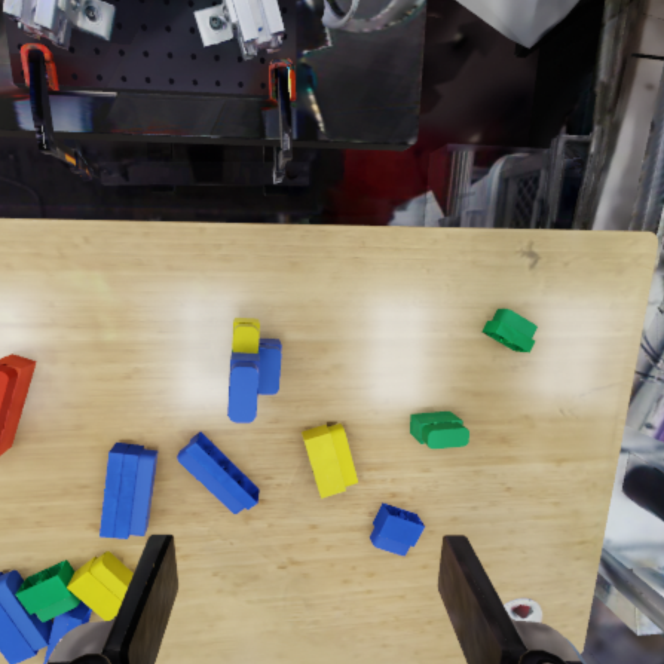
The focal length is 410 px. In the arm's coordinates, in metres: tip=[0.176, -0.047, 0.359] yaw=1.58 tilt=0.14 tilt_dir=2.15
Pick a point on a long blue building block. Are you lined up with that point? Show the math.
Long blue building block: at (238, 490)
Going straight down, the gripper lands at: (261, 330)
Offset right in the image ≈ -0.036 m
Offset up in the image ≈ -0.220 m
Image right, in the arm's axes = (cos(yaw), sin(yaw)) = (cos(1.58), sin(1.58)) = (-0.009, 1.000)
Image up, in the arm's axes = (-sin(yaw), cos(yaw)) = (-1.000, -0.009)
Move = offset right × image right + offset up × image up = -0.036 × (-0.009, 1.000) + (-0.220) × (-1.000, -0.009) = (0.220, -0.034) m
Goal = tip + move = (0.176, -0.047) + (0.220, -0.034) = (0.396, -0.081) m
Distance to move = √(0.220² + (-0.034)²) = 0.223 m
Lined up (within 0.02 m)? 0.223 ≥ 0.02, so no
